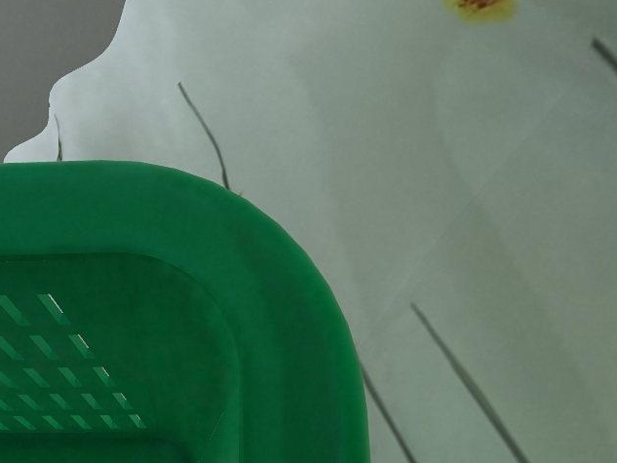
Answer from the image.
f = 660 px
1. From this vantage point, how far off is the surface at (514, 247)?
Roughly 28.1 cm.
2. Give the depth of the surface at (63, 323) relative to the camera.
Roughly 11.6 cm.
3. From where this photo was taken, how far away is the surface at (573, 151)?
Roughly 27.5 cm.
4. Depth of the surface at (348, 202) from the viewer?
Roughly 37.1 cm.
5. How far back from the lens is the surface at (334, 9)?
Roughly 43.3 cm.
6. Give the depth of the surface at (241, 131) relative to the camera.
Roughly 47.4 cm.
7. Checking: how far is the surface at (63, 323) from the surface at (573, 151)?
Roughly 22.6 cm.
